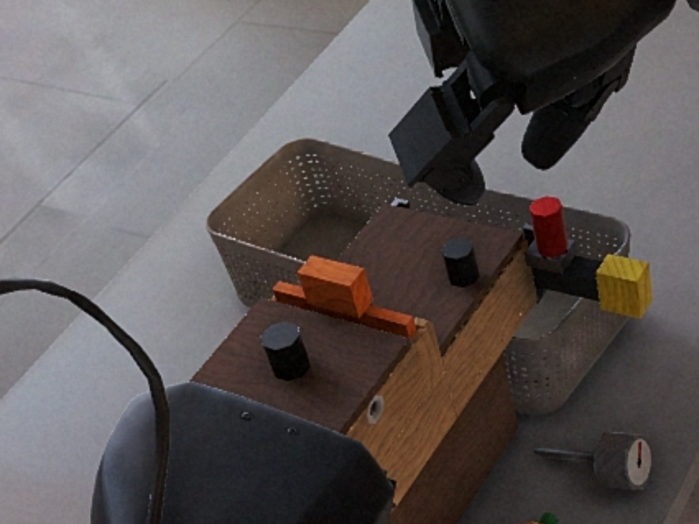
Not the length, the width: how wide is the peg near (543, 222)? Tell me briefly.
The peg near (543, 222) is roughly 15 mm across.
Compute the real length of the peg near (543, 222). Tell me briefly.
In the real world, the longest dimension of the peg near (543, 222) is about 28 mm.
Find the real distance, not the image one, between the thermometer near (611, 462) and the peg near (543, 222). Tell me briefly.
Straight-line distance, the thermometer near (611, 462) to the peg near (543, 222): 119 mm.
distance from camera to the peg near (543, 222)? Tell me briefly.
Looking through the camera, the peg near (543, 222) is about 590 mm away.
Distance of the thermometer near (611, 462) from the lens? Tell me briefly.
The thermometer near (611, 462) is at a depth of 603 mm.
